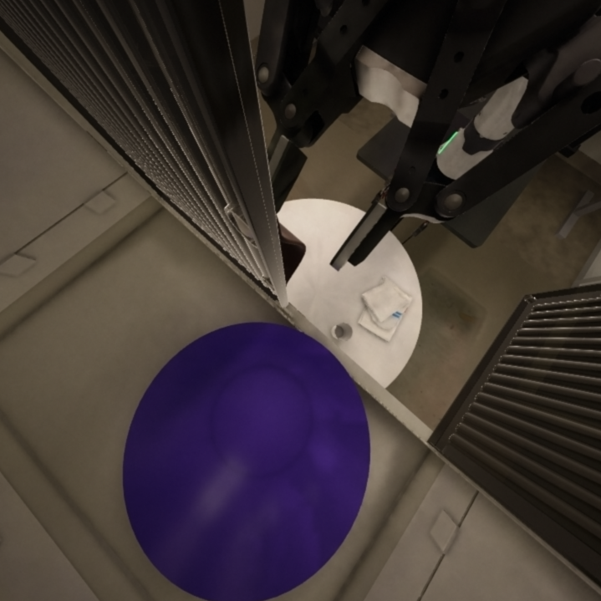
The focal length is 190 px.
Pixel x=453, y=480 and the white towel seen at x=384, y=294: distance? [cm]
=> about 65.5cm
Which object lies further away from the lens, the white towel seen at x=384, y=294 or the purple dish seen at x=242, y=404?
=> the white towel
Looking at this photo, what's the depth of pixel x=419, y=48? [cm]
=> about 6.0cm
By how much does the camera's distance to the white towels seen at x=368, y=319 exceed its distance to pixel x=96, y=438? [cm]
=> about 54.8cm
How far is pixel x=470, y=198 from where the picture was taken? [cm]
=> about 6.7cm
Depth to pixel x=118, y=347, please. [cm]
=> about 22.7cm
Need depth of pixel x=453, y=480 from the camera. [cm]
=> about 17.6cm
Is pixel x=222, y=483 at a shallower depth than pixel x=468, y=547? (yes/no)
=> no
